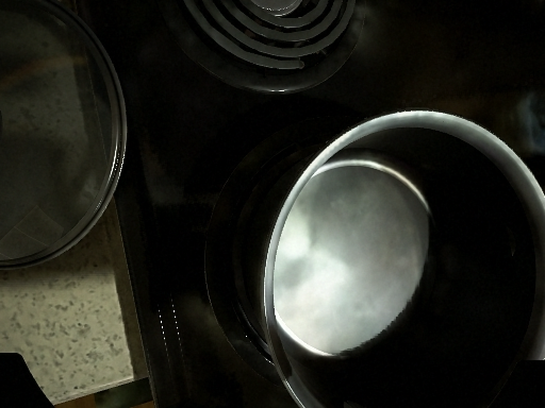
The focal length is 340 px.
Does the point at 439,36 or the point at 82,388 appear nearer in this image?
the point at 82,388

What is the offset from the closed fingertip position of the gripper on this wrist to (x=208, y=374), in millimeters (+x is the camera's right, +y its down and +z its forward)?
(-47, 42, 111)

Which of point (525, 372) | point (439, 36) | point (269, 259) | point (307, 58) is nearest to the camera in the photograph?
point (525, 372)

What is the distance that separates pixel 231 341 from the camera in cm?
25.4

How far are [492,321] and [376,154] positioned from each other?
0.487ft

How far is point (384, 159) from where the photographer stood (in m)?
0.28

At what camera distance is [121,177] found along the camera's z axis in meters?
0.23

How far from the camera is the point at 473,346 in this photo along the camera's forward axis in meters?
0.24

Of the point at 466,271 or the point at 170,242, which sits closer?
the point at 170,242

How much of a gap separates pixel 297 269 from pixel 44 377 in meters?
0.22

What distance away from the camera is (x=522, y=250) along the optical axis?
0.23 meters

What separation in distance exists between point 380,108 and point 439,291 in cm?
16.7

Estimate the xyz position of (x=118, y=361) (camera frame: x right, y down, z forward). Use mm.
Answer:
(-130, 133, 284)

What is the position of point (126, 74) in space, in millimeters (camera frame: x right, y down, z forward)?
(-106, -93, 243)

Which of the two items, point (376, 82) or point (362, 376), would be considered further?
point (376, 82)

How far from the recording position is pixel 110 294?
0.931ft

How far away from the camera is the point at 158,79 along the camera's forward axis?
0.25 metres

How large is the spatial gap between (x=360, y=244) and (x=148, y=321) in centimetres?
16.9

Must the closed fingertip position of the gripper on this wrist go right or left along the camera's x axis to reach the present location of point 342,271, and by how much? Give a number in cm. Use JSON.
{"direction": "right", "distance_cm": 5.7}

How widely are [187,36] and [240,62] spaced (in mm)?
43

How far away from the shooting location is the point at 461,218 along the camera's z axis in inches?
10.78

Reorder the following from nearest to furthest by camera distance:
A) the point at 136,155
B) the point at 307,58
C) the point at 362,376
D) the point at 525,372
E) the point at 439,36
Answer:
the point at 525,372
the point at 136,155
the point at 362,376
the point at 307,58
the point at 439,36

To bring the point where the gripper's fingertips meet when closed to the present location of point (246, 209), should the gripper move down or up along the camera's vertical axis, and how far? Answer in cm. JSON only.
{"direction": "up", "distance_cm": 8.3}

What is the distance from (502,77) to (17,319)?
0.48 metres

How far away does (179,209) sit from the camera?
252mm

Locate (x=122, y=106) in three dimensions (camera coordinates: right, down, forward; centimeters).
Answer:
(-9.7, -6.3, 21.8)

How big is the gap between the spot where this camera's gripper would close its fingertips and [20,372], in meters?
0.12
